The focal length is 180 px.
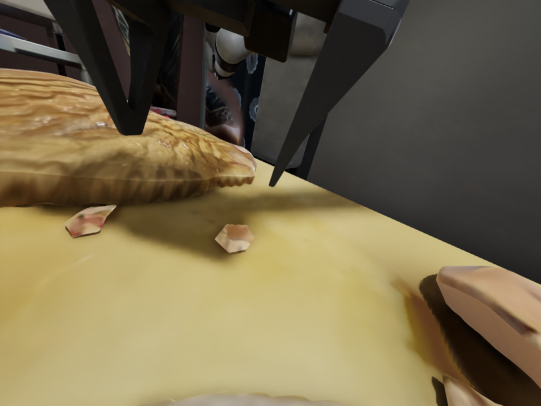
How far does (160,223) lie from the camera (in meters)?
0.150

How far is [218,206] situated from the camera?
0.195 metres

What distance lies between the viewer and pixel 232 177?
0.802ft

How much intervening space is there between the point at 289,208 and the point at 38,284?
0.202 metres

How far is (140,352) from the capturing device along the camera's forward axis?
0.076 meters

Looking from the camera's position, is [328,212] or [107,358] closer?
[107,358]

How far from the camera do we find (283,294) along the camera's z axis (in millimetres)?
116

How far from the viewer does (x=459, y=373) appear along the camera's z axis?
9.7 centimetres

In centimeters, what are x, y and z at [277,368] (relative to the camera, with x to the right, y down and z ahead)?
(0.3, 7.5, 8.2)

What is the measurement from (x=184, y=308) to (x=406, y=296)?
15.6 cm

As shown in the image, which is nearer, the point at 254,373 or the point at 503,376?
the point at 254,373

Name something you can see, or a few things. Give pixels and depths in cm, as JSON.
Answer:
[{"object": "meat trimming", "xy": [493, 309], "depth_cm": 10.2}, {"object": "small pinkish meat scrap", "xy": [238, 237], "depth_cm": 14.8}]

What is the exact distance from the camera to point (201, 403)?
5.4 cm

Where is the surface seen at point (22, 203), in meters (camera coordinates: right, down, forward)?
(-0.182, 0.001, 0.132)

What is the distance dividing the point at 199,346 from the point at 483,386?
0.483 feet

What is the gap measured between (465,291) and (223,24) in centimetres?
22.6

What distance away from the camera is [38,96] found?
0.178 m
